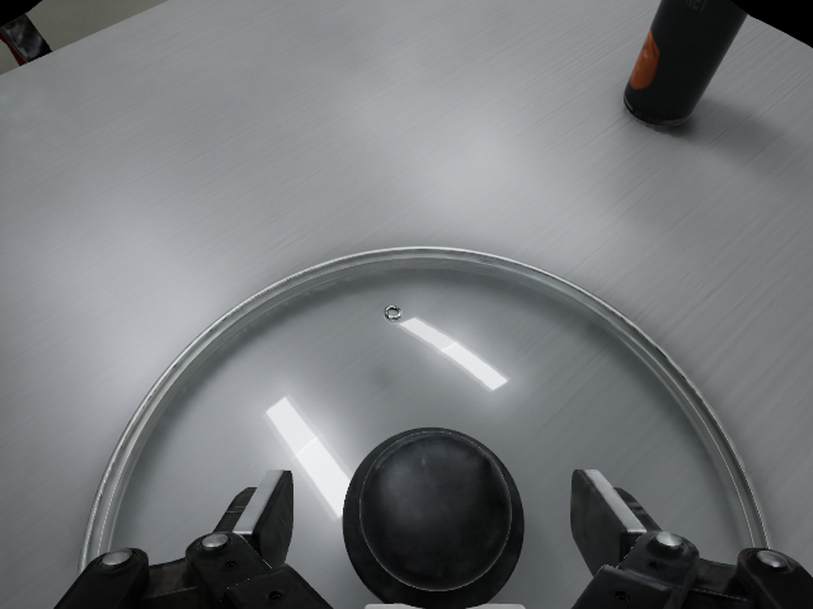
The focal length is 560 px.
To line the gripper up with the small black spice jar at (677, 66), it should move 13 centimeters to the right and 16 centimeters up.
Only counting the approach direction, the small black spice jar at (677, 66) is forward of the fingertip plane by 13 centimeters.
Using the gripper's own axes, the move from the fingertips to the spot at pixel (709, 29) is 14 centimeters to the right, 17 centimeters up and 11 centimeters forward.
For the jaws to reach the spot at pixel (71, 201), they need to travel 18 centimeters to the left, 9 centimeters up and 13 centimeters forward.
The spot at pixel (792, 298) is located 20 centimeters from the end effector's fingertips.
